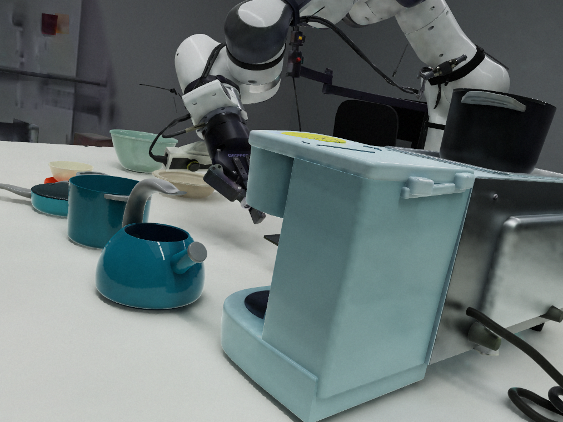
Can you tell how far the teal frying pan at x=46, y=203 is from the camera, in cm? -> 79.7cm
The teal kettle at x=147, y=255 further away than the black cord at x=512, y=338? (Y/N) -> Y
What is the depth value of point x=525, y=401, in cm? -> 49.0cm
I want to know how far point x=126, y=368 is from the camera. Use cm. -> 42.8cm
